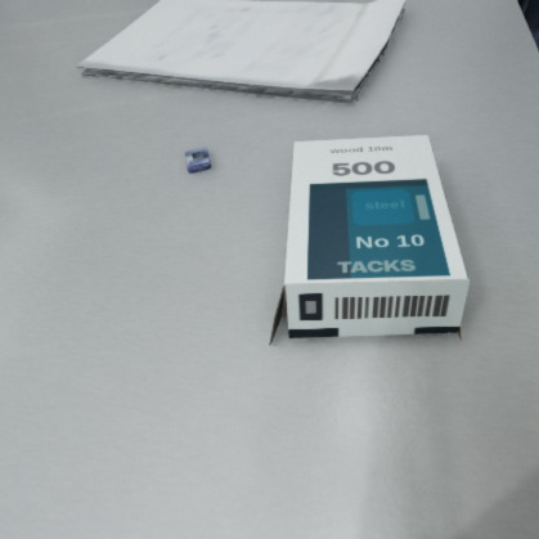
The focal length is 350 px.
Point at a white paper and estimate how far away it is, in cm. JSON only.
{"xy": [255, 59], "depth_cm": 24.9}
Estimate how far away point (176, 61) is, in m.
0.256
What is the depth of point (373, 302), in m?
0.125
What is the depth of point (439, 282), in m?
0.119
